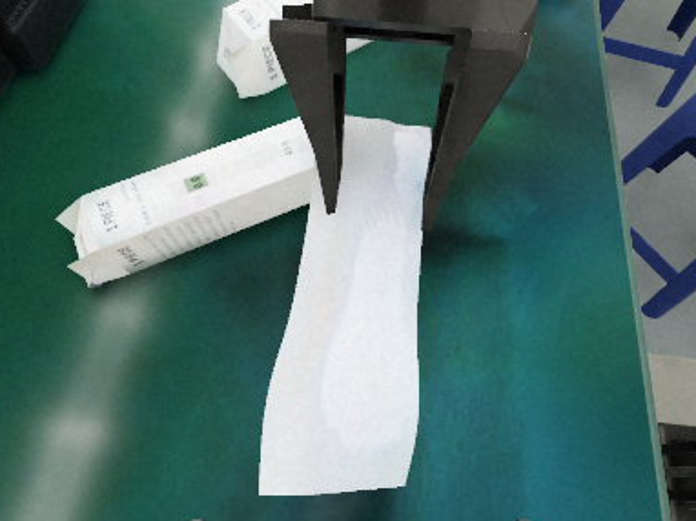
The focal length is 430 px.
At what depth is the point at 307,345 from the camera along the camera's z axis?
0.162m

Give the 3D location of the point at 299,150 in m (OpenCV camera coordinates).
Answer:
(-0.031, -0.067, 0.294)

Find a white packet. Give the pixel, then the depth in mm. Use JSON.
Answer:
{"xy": [352, 429], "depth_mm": 142}

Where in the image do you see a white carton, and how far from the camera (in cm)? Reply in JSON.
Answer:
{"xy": [241, 186], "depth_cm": 28.0}

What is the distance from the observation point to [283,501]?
0.744 feet

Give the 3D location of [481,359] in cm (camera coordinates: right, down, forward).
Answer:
(8.5, 6.6, 26.6)

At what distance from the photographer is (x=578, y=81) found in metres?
0.382

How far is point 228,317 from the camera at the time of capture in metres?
0.281

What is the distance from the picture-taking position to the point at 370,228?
0.189 metres

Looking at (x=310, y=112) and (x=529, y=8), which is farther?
(x=310, y=112)

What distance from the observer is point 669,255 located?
1145 mm

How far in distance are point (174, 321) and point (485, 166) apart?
250 mm

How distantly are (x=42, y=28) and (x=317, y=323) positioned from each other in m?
0.384

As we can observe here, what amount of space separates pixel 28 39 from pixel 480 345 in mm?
416

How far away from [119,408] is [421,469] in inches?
7.26

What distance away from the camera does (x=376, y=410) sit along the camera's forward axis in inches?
5.78

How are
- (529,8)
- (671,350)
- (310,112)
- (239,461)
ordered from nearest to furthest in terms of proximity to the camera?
(529,8), (310,112), (239,461), (671,350)

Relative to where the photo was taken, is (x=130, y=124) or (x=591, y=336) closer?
(x=591, y=336)

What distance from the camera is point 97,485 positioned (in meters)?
0.232
